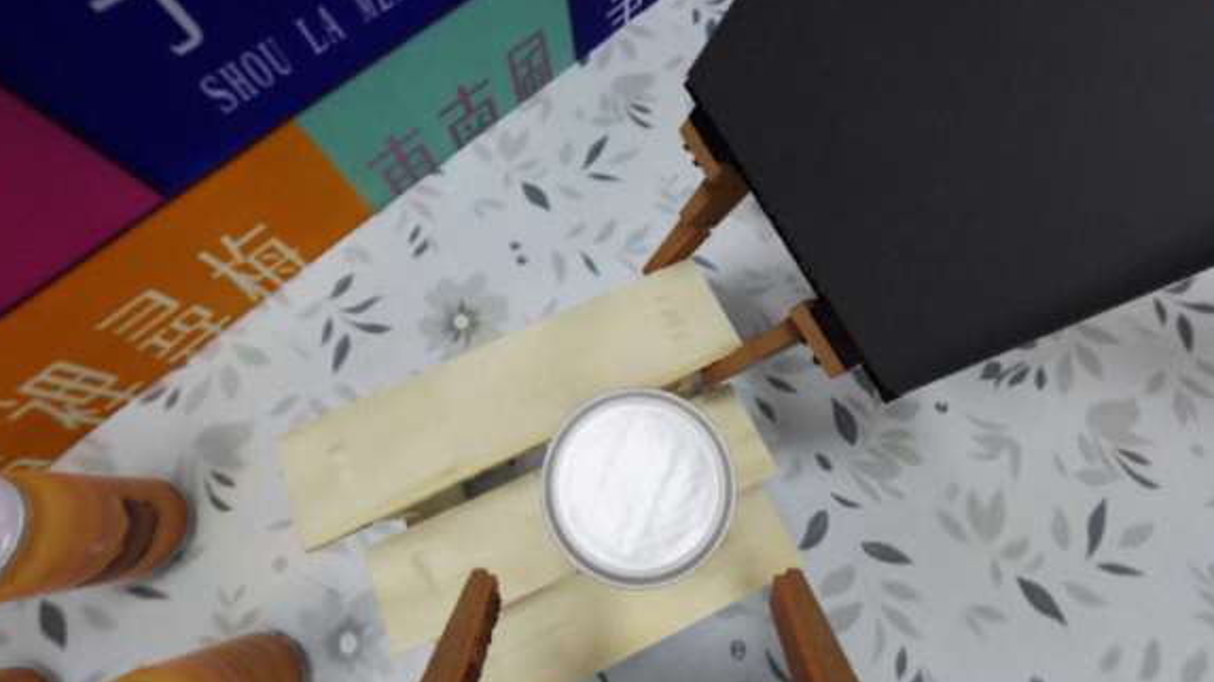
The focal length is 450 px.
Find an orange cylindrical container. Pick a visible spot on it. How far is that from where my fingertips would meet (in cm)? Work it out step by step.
Where the fingertips would meet: at (636, 588), depth ≈ 12.1 cm
Orange cylindrical container: at (115, 539), depth ≈ 25.3 cm
Forward = object depth - fingertip depth = 25.3 - 12.1 = 13.2 cm
Right of the fingertips ≈ -29.1 cm
Down from the fingertips ≈ 3.6 cm
Straight-line distance = sqrt(forward^2 + right^2 + down^2) = sqrt(13.2^2 + (-29.1)^2 + 3.6^2) = 32.2 cm
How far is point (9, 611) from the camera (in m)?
0.286
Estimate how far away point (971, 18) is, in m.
0.104
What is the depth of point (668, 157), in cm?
38.0
